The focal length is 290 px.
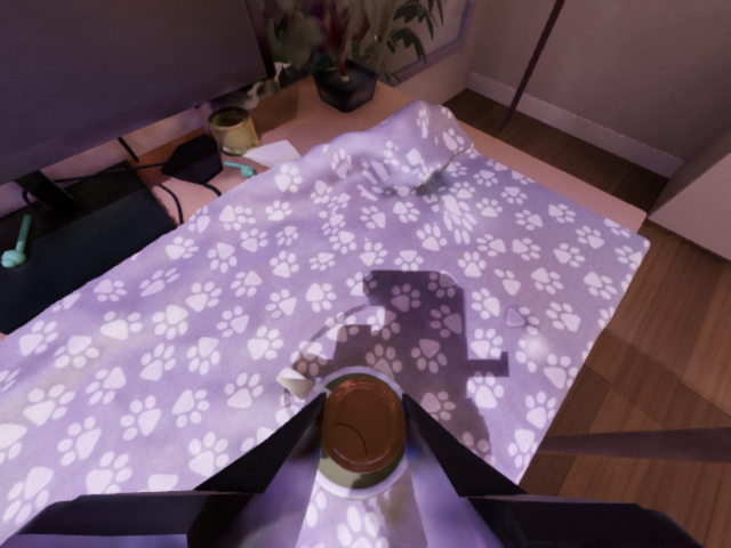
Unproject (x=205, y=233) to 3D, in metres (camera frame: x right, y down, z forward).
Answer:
(-0.199, -0.050, 0.356)

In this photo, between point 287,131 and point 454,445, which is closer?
point 454,445

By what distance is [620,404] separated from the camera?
37.95 inches

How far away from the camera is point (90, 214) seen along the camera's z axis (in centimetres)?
38.2

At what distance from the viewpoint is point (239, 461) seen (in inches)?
2.95

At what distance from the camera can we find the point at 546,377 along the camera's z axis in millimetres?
284

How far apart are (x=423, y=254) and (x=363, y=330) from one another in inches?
4.87

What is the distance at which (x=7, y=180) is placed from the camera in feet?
0.883

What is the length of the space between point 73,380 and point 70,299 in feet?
0.278

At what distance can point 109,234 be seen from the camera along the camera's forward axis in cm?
36.6

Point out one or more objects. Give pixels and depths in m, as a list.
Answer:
- black angular container [205, 151]: 0.453 m
- potted plant [354, 78]: 0.525 m
- teal stick [16, 257]: 0.332 m

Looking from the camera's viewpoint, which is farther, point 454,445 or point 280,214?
point 280,214

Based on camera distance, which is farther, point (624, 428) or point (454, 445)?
point (624, 428)

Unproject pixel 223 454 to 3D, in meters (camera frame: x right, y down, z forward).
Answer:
(-0.123, 0.156, 0.249)

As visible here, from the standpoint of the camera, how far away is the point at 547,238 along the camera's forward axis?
374mm

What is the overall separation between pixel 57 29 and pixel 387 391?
38.3 cm

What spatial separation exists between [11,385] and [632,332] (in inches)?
62.04

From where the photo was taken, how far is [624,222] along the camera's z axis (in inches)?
15.70
